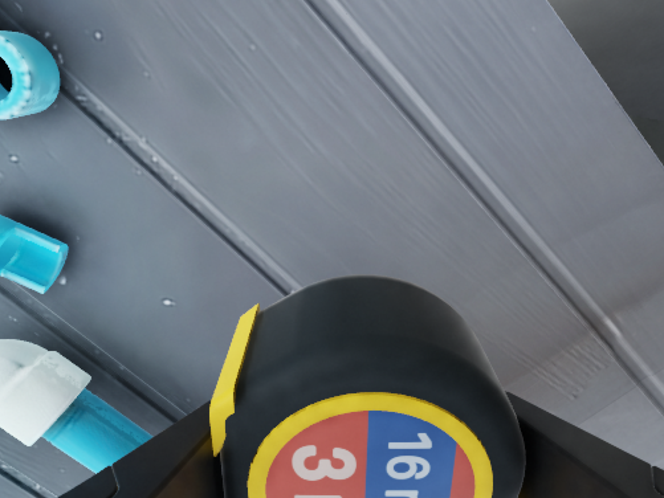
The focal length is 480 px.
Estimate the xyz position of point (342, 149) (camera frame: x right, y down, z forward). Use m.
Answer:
(0.004, -0.036, 0.170)

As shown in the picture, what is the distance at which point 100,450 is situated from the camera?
0.584 feet

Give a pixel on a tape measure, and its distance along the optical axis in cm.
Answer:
[355, 370], 7.5 cm

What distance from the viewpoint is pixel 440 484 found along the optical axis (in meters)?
0.082

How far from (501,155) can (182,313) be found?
0.136 metres

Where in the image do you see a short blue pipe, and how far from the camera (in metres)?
(40, 69), 0.148 metres

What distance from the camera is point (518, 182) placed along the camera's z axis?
17.5cm

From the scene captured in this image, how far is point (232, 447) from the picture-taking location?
0.080 m

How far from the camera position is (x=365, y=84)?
0.162 meters

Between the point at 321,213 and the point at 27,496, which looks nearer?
the point at 321,213

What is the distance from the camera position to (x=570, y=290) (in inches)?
7.59

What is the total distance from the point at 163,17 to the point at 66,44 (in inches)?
1.32

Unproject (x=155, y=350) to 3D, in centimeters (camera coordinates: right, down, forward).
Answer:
(-7.3, 4.2, 19.8)

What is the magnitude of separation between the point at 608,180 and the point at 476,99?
0.059 meters

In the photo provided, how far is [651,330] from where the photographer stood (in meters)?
0.199

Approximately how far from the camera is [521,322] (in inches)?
7.72

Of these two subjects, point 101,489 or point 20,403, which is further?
point 20,403

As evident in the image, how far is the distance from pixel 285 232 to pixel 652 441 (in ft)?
0.632

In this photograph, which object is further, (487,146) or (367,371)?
(487,146)
